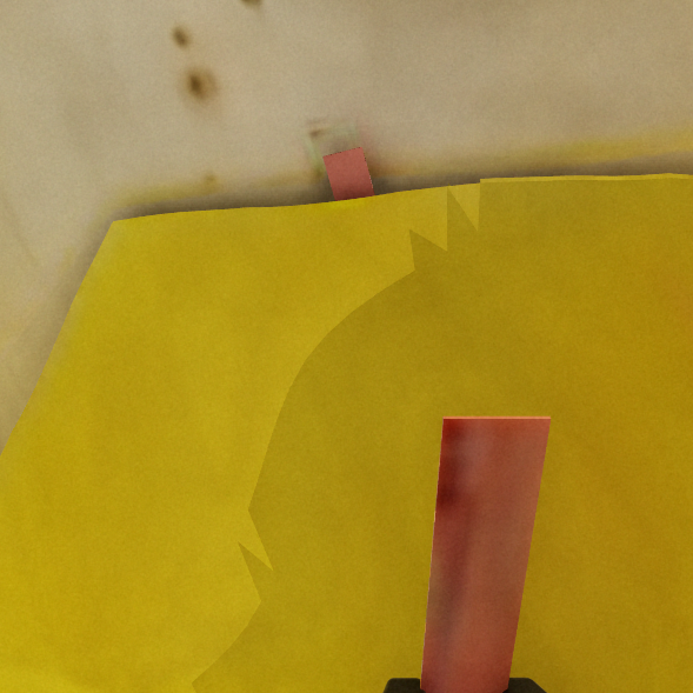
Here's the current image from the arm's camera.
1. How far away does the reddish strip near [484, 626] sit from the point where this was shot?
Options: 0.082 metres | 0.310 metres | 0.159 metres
0.082 metres
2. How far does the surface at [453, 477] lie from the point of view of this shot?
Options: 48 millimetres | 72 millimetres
72 millimetres
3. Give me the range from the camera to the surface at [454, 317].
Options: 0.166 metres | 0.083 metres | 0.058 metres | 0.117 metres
0.166 metres
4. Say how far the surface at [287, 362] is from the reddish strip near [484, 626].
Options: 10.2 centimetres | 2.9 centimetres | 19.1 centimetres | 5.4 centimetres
10.2 centimetres
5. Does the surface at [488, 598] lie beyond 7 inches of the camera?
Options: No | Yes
No
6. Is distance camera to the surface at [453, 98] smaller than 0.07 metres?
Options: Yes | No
No
